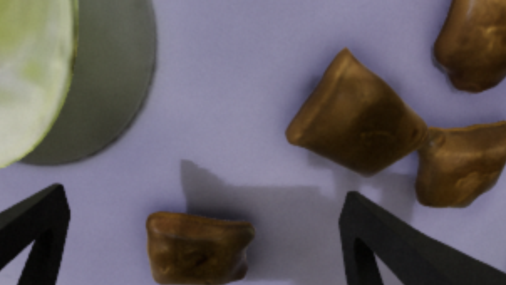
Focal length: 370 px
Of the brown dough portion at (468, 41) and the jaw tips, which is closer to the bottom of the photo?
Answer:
the jaw tips
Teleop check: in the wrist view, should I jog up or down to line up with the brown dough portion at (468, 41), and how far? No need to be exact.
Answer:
up 4 centimeters
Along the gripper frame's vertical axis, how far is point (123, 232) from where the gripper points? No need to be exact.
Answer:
down 11 centimeters
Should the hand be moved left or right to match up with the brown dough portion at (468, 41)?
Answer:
right
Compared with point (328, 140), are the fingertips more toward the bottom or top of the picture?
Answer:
bottom
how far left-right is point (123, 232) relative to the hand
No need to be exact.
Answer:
left 6 centimeters
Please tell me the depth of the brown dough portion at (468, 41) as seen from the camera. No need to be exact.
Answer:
approx. 15 centimeters
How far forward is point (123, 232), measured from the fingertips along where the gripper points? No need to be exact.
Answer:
approx. 9 centimeters
